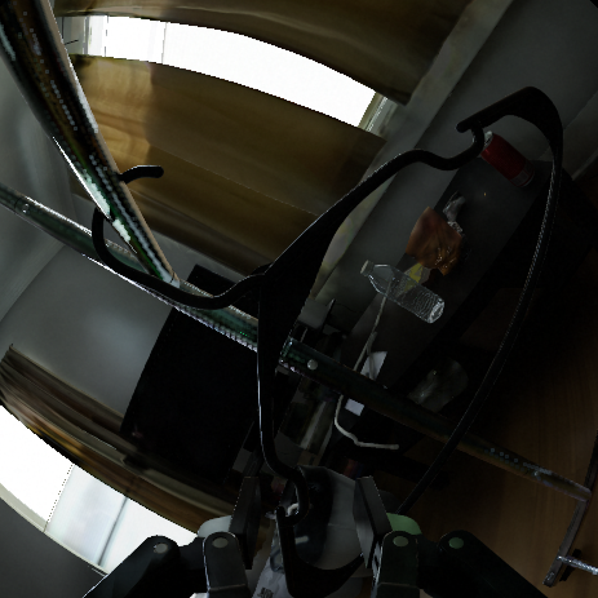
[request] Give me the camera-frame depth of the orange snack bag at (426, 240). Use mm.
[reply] 654 millimetres
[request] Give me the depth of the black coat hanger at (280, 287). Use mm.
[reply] 131 millimetres
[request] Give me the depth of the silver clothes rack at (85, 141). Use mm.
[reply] 76 millimetres
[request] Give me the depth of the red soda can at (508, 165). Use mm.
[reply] 464 millimetres
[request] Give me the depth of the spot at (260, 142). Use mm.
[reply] 1028 millimetres
